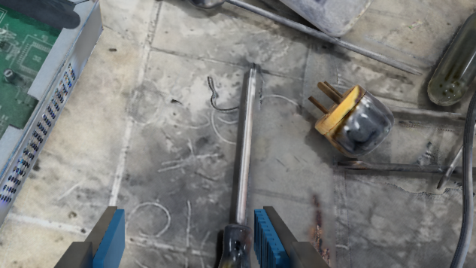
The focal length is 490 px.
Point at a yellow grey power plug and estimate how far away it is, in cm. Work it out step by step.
Location: (365, 129)
Opposite edges: (327, 139), (367, 91)
Apparent size = √((367 − 327)² + (139 − 91)²) = 62 px
Actual size ≈ 3.5 cm
Distance from the camera = focal length × actual size ÷ apparent size = 490 × 3.5 ÷ 62 = 27.7 cm
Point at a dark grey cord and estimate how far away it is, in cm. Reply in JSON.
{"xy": [465, 240], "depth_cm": 24.8}
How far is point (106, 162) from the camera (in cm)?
28.4
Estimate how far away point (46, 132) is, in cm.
27.4
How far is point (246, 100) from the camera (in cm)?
29.1
